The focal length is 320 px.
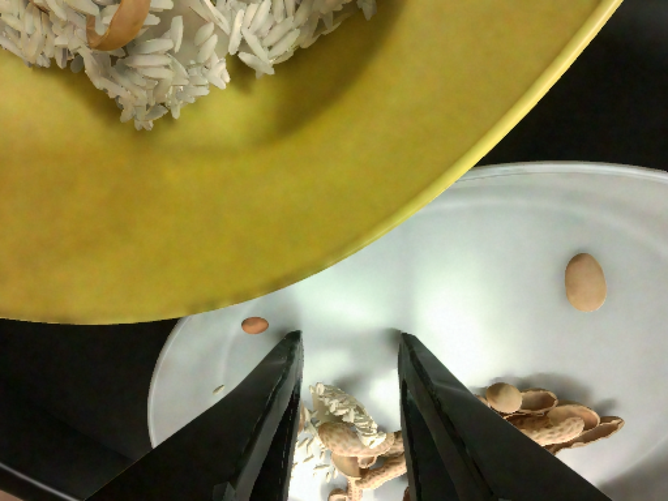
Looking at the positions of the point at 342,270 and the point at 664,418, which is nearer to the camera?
the point at 342,270

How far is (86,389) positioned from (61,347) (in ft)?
0.068

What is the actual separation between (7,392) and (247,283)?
0.146 m

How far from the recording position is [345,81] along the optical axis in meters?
0.063

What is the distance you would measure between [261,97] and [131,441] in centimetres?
14.7

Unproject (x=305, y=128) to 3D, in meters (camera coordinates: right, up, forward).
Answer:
(-0.006, 0.025, 0.064)

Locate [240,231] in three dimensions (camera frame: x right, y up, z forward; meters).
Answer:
(-0.014, 0.003, 0.046)

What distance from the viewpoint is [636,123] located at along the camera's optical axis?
6.9 cm

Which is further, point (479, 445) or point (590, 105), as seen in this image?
point (590, 105)

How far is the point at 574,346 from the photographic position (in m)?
0.095

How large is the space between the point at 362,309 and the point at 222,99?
0.064m

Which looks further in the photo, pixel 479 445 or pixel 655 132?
pixel 655 132

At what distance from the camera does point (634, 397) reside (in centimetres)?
10.4

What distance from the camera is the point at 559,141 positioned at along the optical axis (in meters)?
0.072

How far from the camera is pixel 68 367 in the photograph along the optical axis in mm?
112

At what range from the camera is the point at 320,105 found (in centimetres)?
6.5

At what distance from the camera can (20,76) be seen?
0.211ft

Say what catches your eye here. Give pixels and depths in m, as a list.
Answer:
- peanut shell (534, 398): 0.103 m
